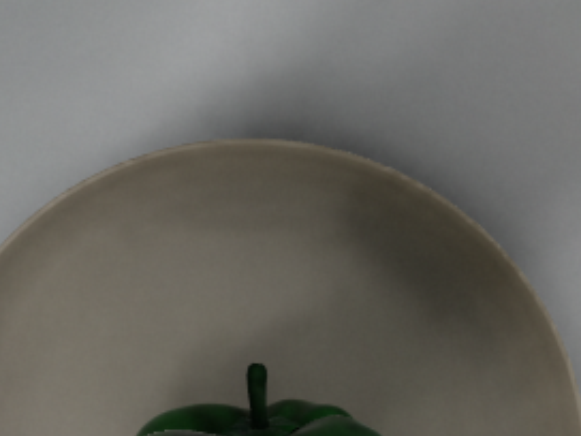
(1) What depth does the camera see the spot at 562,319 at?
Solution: 24.1 cm
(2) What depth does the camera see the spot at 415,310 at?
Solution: 23.6 cm
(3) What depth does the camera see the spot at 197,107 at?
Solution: 24.1 cm
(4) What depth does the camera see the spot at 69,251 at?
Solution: 22.9 cm
